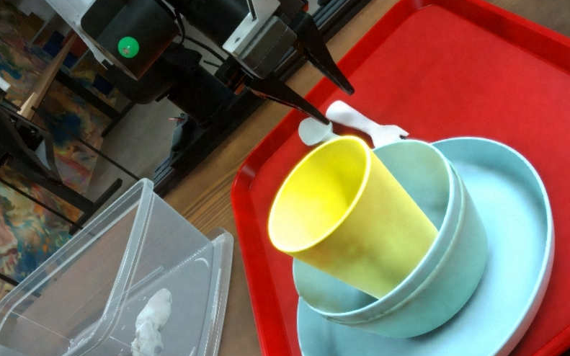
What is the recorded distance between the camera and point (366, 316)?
0.310 metres

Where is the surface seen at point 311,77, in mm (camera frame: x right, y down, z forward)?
(32, -121, 696)

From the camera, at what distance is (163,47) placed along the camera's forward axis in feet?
1.677

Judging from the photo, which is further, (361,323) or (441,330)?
(441,330)

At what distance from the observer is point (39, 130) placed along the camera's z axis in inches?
18.89

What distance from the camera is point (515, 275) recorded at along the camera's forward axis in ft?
1.041

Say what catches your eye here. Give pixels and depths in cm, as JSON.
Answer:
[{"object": "yellow cup", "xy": [359, 202], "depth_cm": 29.4}, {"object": "light green bowl", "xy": [444, 300], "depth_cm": 31.1}, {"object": "white fork", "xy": [356, 121], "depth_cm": 53.0}]

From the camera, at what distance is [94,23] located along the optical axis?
481 millimetres

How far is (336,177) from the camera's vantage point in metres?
0.363

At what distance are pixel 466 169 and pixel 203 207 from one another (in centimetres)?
38.8

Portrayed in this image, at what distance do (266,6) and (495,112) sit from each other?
0.598 feet

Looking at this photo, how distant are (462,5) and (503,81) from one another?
0.386 ft

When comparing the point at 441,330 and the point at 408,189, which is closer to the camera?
the point at 441,330

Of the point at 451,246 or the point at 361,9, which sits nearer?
the point at 451,246

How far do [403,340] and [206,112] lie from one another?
0.483m

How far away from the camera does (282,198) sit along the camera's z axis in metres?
0.356

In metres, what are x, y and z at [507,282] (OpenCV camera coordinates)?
(0.123, 0.057, 0.319)

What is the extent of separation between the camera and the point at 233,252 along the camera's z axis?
58.6cm
